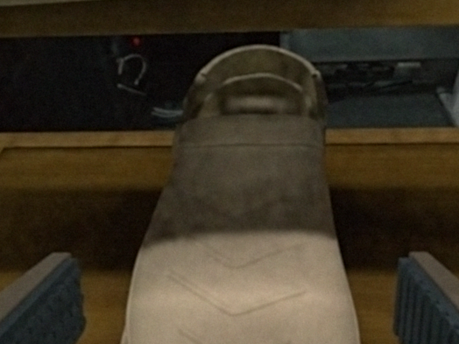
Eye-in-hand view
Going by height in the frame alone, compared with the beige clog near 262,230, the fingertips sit lower.
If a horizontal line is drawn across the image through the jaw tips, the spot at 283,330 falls below it.
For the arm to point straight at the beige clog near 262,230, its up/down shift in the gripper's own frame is 1.2 centimetres down.
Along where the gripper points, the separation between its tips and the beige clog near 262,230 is 6.5 centimetres.
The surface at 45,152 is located 29.4 centimetres from the end effector's fingertips.
